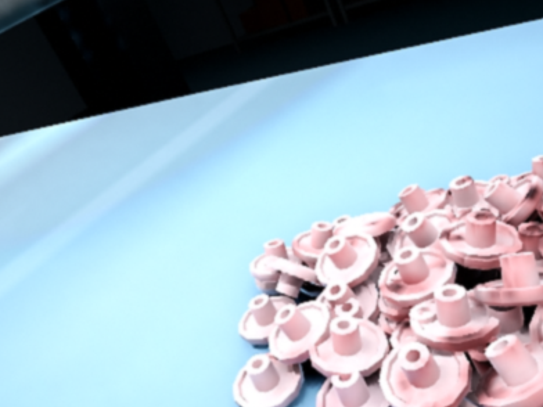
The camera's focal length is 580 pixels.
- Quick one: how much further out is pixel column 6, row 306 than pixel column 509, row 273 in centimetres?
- Approx. 12.8 centimetres
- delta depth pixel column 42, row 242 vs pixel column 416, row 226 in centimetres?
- Approx. 15.6 centimetres
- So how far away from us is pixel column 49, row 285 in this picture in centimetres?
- Approx. 22.9 centimetres
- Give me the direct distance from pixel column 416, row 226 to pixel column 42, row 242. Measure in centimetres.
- Approx. 21.2 centimetres
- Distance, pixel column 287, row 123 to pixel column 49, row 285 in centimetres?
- Approx. 13.0 centimetres
